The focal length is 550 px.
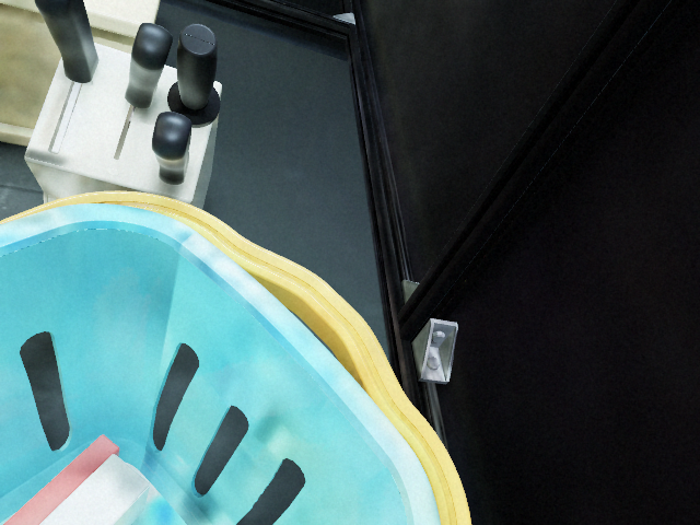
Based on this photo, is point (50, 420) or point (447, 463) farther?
point (50, 420)

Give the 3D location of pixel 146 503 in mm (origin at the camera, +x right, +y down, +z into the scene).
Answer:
(-95, 113, 258)

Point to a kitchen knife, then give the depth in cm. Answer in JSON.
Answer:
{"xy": [144, 54], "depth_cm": 20.5}

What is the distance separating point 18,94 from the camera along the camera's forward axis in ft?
1.17

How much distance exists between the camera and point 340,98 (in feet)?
1.87

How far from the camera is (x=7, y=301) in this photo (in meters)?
0.19

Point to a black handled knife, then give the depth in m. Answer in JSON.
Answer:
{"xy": [82, 57], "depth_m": 0.234}

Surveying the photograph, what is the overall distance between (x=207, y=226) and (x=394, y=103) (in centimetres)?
35.5

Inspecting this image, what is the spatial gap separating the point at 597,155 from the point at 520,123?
2.91 inches

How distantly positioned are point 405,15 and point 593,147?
1.148 feet

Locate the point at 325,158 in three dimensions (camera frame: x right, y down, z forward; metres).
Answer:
(-0.022, -0.093, 0.492)

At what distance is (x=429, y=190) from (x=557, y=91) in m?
0.17

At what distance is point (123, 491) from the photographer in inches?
8.98

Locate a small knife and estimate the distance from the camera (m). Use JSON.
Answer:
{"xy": [171, 159], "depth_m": 0.205}

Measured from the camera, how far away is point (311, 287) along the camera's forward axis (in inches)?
8.59

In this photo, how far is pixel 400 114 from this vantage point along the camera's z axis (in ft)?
1.66

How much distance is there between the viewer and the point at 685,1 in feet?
0.67

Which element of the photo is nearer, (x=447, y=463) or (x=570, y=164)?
(x=447, y=463)

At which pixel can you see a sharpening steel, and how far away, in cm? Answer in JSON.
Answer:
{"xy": [193, 37], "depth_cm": 21.0}

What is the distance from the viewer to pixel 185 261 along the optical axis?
0.21 m

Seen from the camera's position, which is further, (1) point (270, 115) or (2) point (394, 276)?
(1) point (270, 115)
